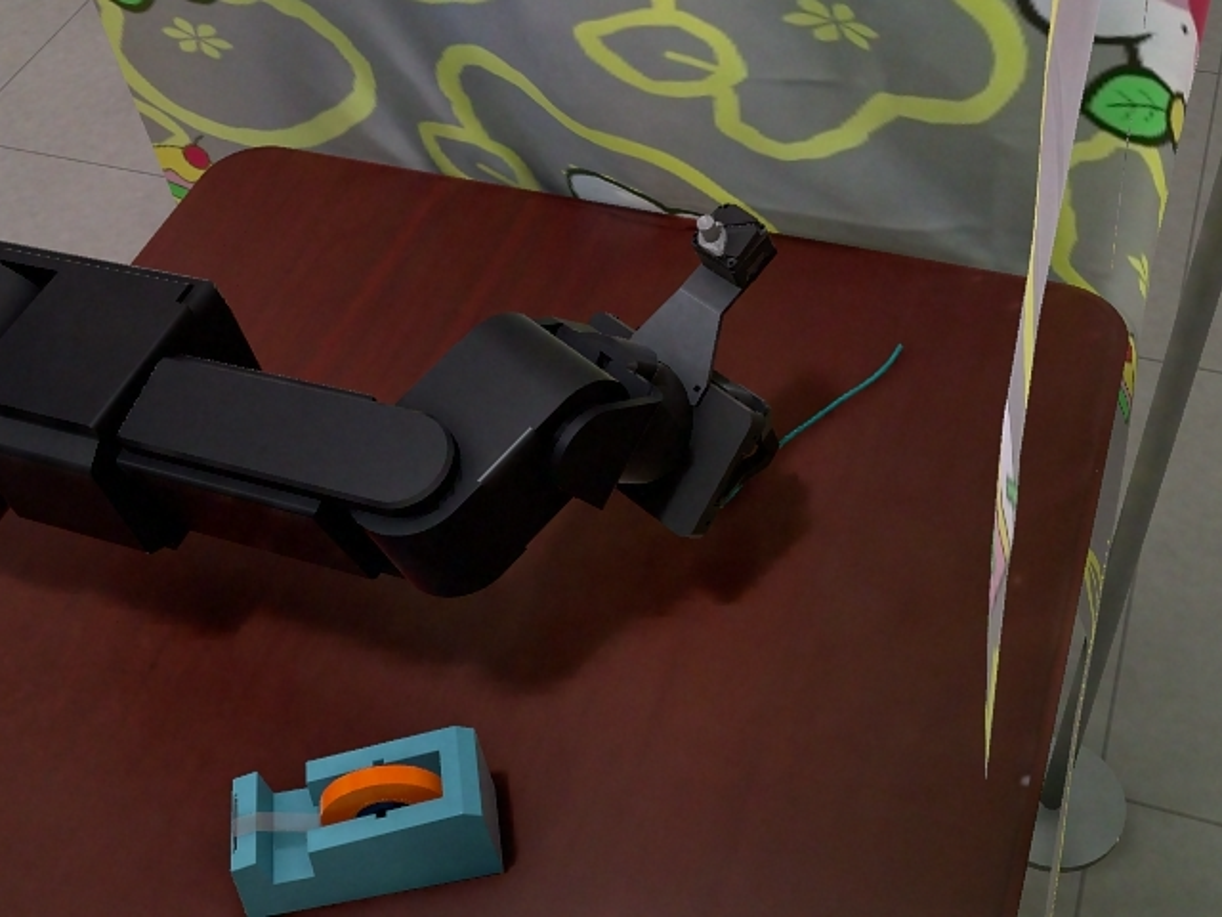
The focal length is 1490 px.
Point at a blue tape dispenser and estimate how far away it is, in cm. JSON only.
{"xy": [428, 853], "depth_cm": 63.5}
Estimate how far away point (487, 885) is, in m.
0.659
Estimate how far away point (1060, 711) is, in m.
1.524
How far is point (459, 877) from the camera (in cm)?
65.7
